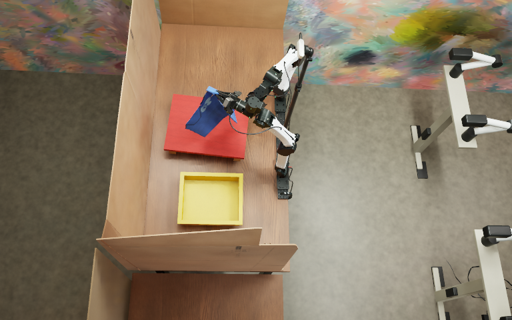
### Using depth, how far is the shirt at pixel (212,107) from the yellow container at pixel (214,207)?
About 0.58 meters

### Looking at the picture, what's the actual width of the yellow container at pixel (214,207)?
About 0.35 meters

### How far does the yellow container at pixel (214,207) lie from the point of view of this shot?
About 2.75 meters

